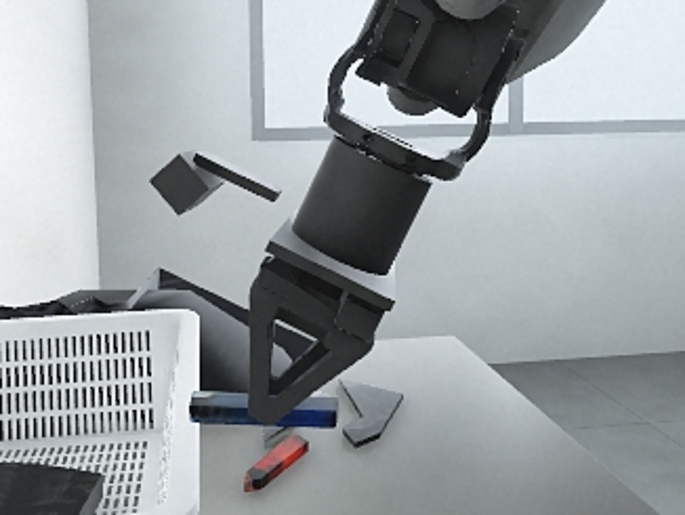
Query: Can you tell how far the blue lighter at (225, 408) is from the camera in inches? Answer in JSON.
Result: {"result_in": 16.1}
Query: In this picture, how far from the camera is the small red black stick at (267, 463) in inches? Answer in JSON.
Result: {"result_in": 26.0}
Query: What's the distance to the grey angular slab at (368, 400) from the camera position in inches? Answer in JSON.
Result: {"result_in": 31.8}
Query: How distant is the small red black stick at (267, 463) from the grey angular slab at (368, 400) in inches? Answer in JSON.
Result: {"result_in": 6.9}
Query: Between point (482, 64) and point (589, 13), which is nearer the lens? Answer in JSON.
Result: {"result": "point (482, 64)"}
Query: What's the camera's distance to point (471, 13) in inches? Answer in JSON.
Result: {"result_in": 13.2}
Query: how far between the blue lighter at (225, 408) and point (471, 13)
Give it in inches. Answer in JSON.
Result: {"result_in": 9.5}
